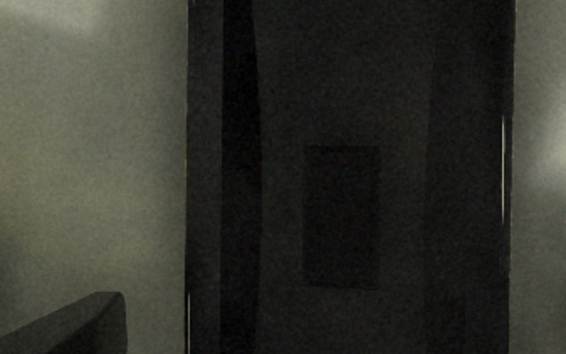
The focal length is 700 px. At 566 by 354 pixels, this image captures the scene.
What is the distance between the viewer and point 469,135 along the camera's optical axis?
96 millimetres

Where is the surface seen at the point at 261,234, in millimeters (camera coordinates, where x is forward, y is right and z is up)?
(105, -3, -8)

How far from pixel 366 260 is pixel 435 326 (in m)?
0.01

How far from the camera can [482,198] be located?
0.10 metres

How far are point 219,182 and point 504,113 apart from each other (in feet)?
0.14

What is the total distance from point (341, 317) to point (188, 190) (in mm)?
30

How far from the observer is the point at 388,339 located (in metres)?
0.10

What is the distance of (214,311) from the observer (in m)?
0.11

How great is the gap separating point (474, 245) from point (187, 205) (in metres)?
0.04

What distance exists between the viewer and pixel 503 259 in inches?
3.77

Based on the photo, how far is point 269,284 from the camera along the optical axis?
105mm

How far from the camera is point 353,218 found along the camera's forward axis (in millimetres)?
101

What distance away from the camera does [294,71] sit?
102 mm

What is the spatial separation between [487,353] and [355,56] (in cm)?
4.6

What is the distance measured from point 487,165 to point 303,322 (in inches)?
1.39

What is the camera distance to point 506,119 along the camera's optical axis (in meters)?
0.09

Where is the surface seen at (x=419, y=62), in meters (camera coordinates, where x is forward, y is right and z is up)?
(0.097, 0.019, 0.016)

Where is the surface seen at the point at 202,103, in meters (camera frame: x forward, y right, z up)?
(0.104, -0.012, 0.011)
